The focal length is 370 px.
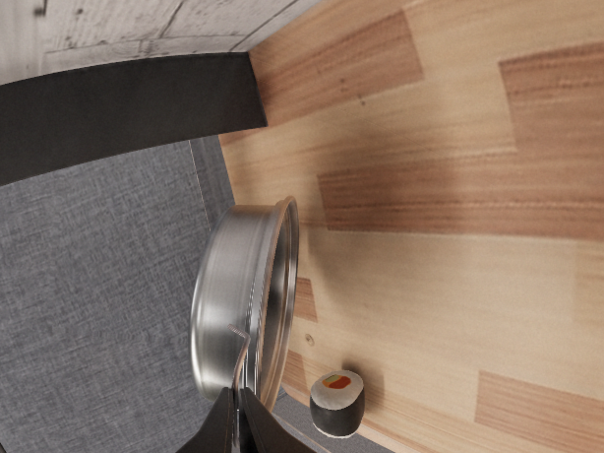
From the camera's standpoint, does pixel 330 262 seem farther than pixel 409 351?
Yes

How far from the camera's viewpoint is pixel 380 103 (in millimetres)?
150

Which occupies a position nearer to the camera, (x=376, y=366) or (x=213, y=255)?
(x=213, y=255)

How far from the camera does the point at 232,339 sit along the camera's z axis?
114mm

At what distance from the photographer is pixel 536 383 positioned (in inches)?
4.79

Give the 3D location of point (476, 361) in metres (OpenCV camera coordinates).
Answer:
(0.079, 0.056, 0.144)

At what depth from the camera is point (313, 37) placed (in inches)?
6.44

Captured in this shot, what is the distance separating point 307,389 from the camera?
0.837 ft

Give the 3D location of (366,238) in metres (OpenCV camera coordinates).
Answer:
(0.031, 0.006, 0.178)

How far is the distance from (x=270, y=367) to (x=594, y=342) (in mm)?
152

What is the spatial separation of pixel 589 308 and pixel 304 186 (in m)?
0.150

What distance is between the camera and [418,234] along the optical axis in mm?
155

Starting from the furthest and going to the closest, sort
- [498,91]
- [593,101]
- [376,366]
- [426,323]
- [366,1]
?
[376,366], [426,323], [366,1], [498,91], [593,101]

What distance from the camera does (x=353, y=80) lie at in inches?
6.13

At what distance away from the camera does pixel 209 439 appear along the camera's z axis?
57 mm

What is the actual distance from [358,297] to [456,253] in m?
0.066

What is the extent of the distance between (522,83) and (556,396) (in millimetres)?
115
